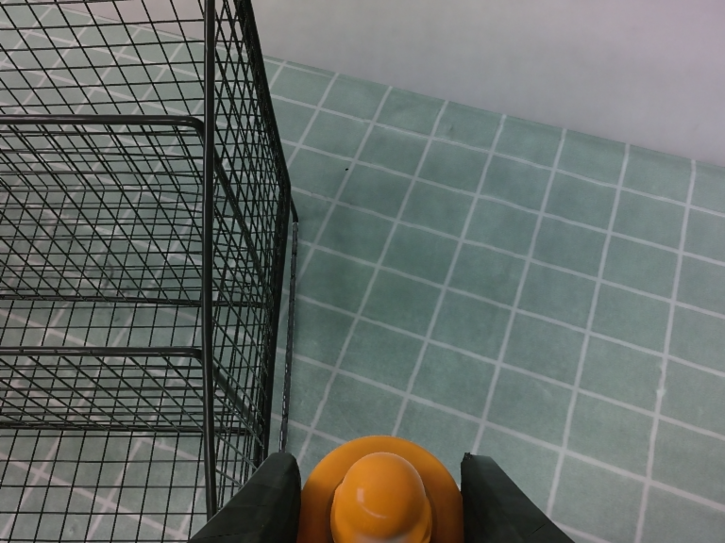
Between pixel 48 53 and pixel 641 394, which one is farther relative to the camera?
pixel 48 53

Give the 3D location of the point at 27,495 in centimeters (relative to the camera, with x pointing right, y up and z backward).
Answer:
(-19.4, -13.0, -33.8)

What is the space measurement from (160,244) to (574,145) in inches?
12.31

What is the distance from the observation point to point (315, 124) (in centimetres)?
45.8

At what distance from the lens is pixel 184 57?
1.630 feet

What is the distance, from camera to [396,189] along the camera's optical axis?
42.5 centimetres

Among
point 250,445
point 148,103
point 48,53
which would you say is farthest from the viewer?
point 48,53

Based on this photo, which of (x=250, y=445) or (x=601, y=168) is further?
(x=601, y=168)

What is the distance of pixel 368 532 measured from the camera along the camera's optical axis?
7.7 centimetres

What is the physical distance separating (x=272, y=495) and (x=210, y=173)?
0.14 m

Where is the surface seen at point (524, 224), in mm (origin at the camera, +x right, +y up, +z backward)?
(113, 33, -407)

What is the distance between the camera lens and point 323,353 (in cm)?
36.8

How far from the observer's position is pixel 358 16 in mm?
426

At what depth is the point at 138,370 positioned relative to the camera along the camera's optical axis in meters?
0.37

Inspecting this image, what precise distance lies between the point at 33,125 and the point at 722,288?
525 mm

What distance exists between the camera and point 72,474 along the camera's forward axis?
0.34 meters

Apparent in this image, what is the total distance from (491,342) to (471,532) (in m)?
0.28
